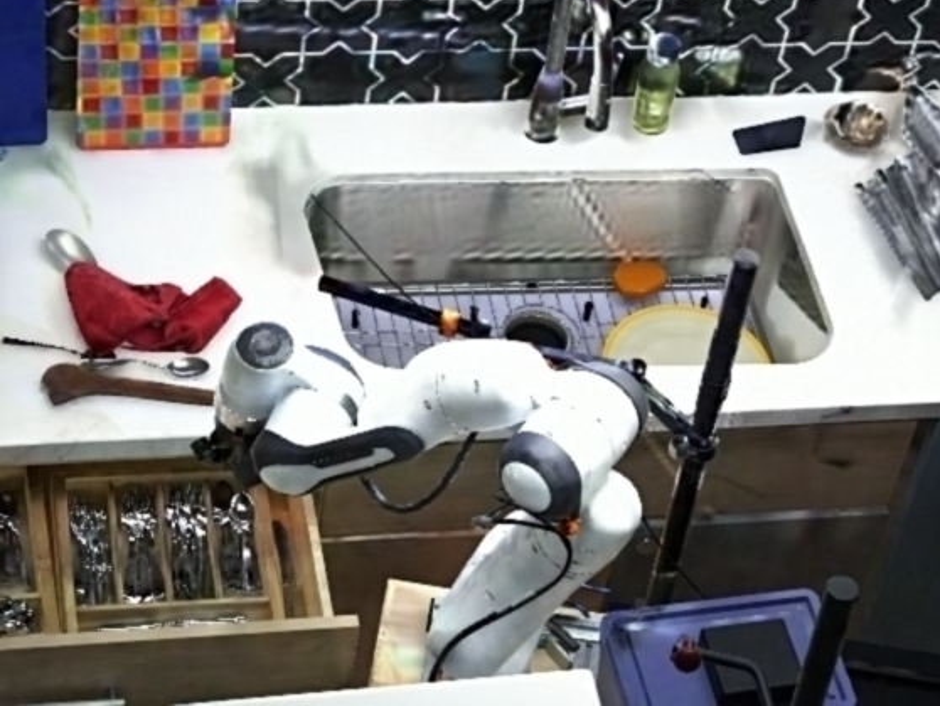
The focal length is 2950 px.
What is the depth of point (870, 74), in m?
4.683
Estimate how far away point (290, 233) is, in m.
4.316
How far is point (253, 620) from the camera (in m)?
4.060
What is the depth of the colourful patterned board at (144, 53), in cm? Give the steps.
Real size ≈ 22.8 cm
Opposite edges: (77, 52), (234, 55)
Size in the image = √((234 - 77)² + (55 - 52)²) = 157 px
Depth = focal length · real size / size in the image = 2950 · 22.8 / 157 = 428.4 cm
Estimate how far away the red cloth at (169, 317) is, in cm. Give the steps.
Real size ≈ 21.6 cm
Opposite edges: (71, 306), (223, 323)
Size in the image = √((223 - 71)² + (323 - 306)²) = 153 px
Depth = focal length · real size / size in the image = 2950 · 21.6 / 153 = 416.5 cm
